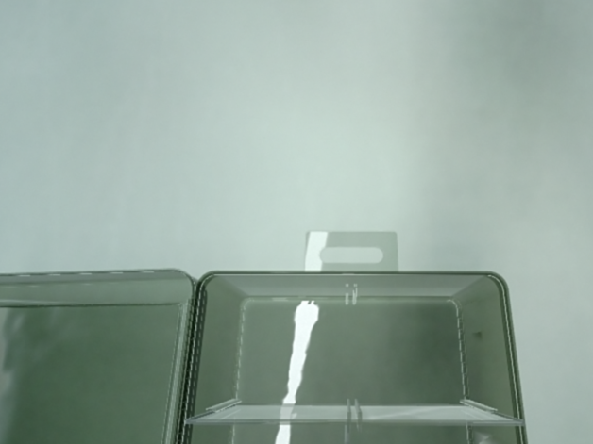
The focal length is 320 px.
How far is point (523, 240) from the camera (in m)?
0.172
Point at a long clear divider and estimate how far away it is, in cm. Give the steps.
Pixel: (422, 416)
Edges: (194, 415), (510, 415)
Size in pixels = 510 - 194 = 316 px
Real size ≈ 11.4 cm
Distance = focal length · real size / size in pixels = 320 · 11.4 / 316 = 11.5 cm
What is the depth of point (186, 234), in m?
0.173
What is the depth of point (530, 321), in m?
0.161
